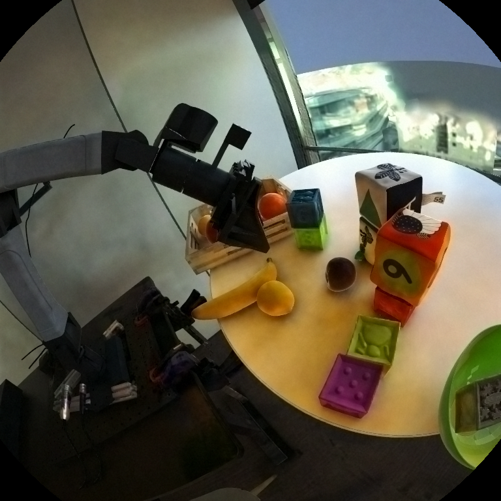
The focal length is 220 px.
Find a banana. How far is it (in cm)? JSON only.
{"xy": [227, 304], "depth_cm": 34.8}
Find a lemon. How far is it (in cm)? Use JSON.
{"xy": [281, 297], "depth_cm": 30.3}
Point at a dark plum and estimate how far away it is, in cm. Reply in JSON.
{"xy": [345, 269], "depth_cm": 29.7}
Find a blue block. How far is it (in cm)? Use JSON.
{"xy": [305, 204], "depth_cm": 36.3}
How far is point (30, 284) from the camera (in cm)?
20.8
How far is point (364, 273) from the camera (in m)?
0.336
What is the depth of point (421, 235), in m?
0.177
